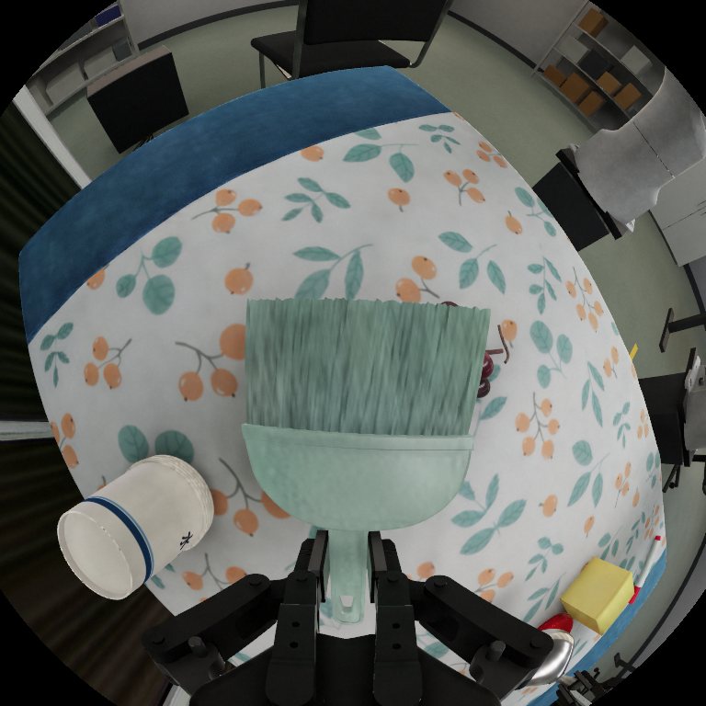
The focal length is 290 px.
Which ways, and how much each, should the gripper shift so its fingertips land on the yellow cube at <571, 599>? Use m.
right 0.266 meters, down 0.193 meters, forward 0.066 meters
